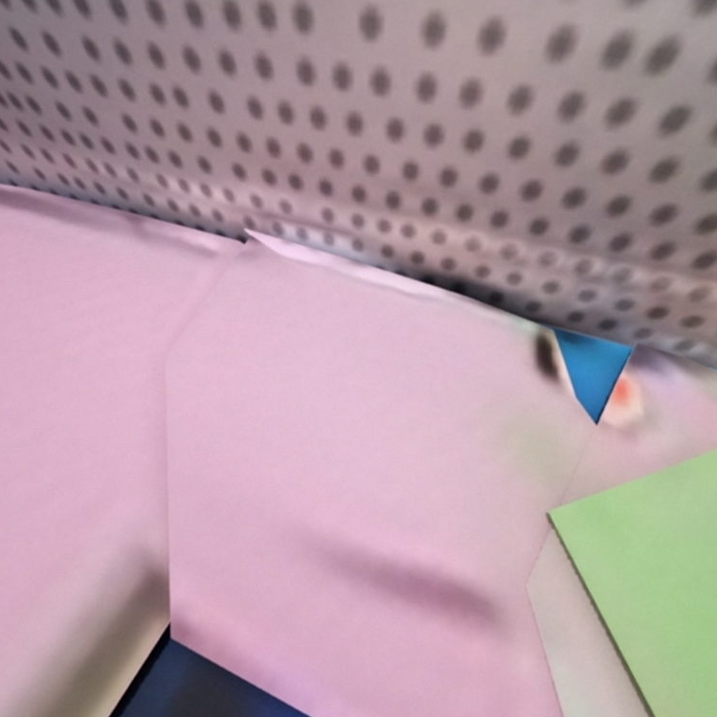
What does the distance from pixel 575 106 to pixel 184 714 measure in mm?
144

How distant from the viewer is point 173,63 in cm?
9.2

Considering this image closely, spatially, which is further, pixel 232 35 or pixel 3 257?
pixel 3 257

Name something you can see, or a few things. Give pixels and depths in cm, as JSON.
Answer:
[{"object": "pink paper", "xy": [345, 511], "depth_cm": 7.0}]

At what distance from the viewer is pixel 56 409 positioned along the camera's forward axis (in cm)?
8.9

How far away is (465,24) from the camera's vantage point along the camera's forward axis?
0.06 metres

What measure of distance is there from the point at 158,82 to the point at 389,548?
14.8 cm

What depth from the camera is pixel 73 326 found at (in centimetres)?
10.5

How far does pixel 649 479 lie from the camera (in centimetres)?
7.1

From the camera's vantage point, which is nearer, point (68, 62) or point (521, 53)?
point (521, 53)

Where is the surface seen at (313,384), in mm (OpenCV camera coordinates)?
(-12, 7, 89)

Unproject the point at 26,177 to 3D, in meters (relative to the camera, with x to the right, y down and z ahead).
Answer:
(-0.156, -0.087, 0.155)

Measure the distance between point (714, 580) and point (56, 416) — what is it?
15.8 cm

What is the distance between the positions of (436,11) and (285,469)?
108 millimetres

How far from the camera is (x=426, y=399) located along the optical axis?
8.6 cm

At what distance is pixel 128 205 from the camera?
0.471ft

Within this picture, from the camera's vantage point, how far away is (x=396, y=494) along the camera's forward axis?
72 millimetres

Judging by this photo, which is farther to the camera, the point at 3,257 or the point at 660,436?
the point at 3,257
